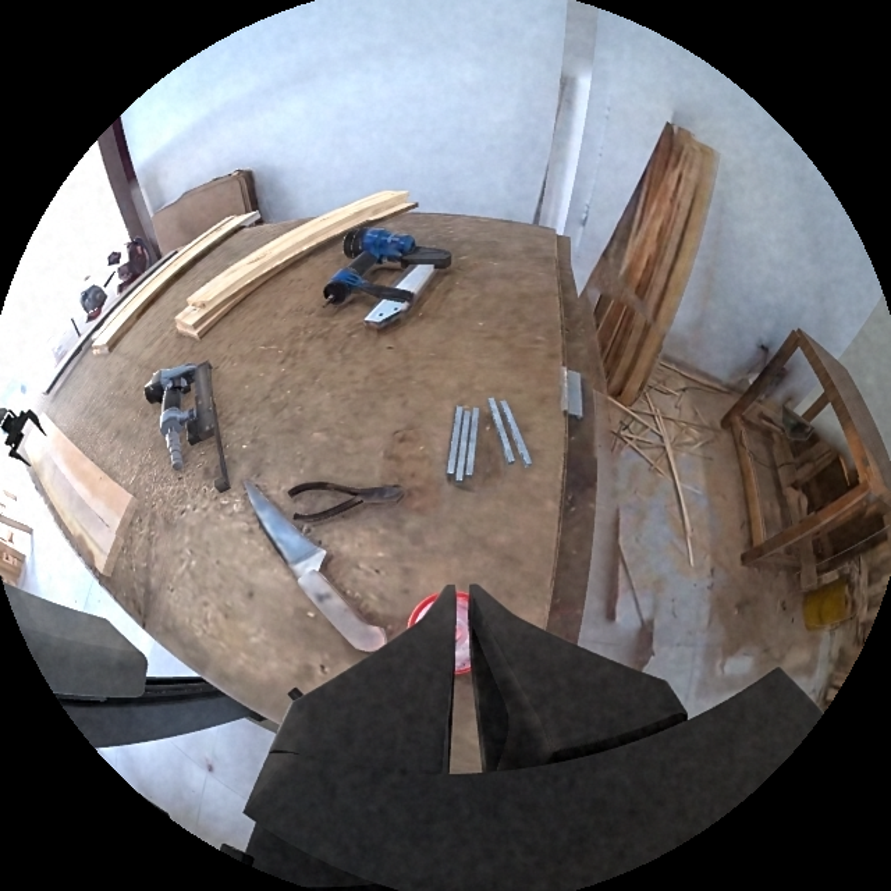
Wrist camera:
My fingers vs the knife at x=280, y=528: how far apart, left to right in cm?
Answer: 21.6 cm to the left
My fingers vs point x=398, y=494: how far apart, left to right in cm?
Answer: 6.3 cm to the left
My fingers vs point x=371, y=490: how far apart, left to right in cm?
Answer: 9.9 cm to the left
Does the TCP fall short of the knife at x=280, y=528 after 14 cm along its heading? Yes or no?
Answer: yes
